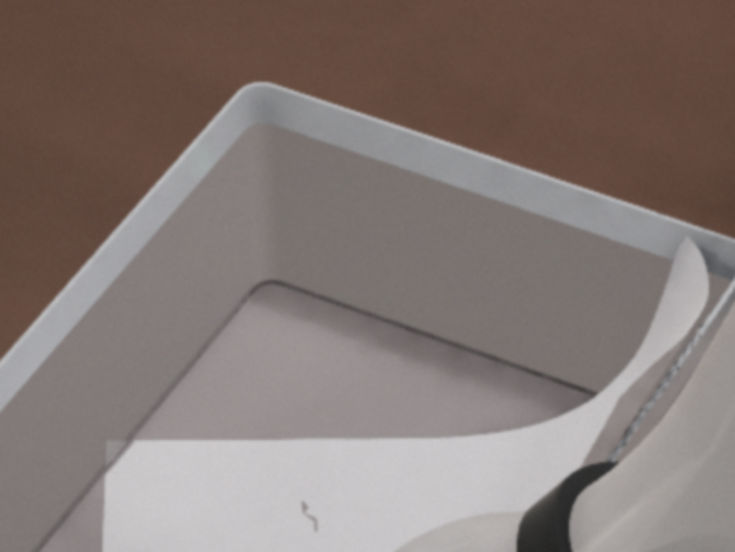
> Guess how far point 97,532 is from the lens.
1.83 m.
> Range to point 396,97?
2.05 m.
> i need the depth for point 704,114
2.04 m.
> How do point 665,450 and point 38,202 compare, which is closer to the camera?
Point 665,450.
> Can you tell how far point 56,21 is from the camera?
2.09 m.
> What's the distance from my viewpoint to point 512,21?
2.09 m.
